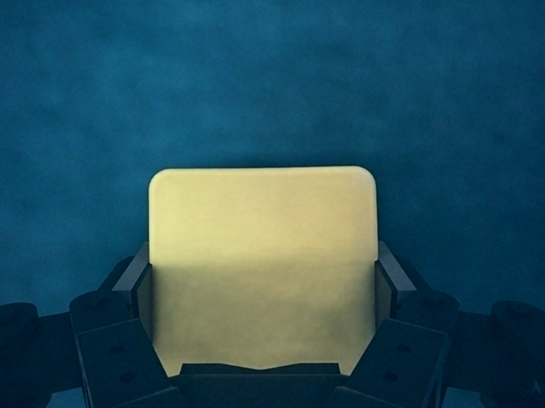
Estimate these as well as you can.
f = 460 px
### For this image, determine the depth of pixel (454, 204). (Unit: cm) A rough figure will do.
17 cm

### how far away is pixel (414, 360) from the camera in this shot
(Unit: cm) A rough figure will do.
8 cm

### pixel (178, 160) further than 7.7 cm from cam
yep

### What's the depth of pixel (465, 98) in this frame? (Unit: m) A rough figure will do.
0.17 m

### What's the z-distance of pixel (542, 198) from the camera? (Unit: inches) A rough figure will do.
7 in

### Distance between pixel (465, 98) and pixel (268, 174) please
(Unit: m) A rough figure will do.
0.09 m

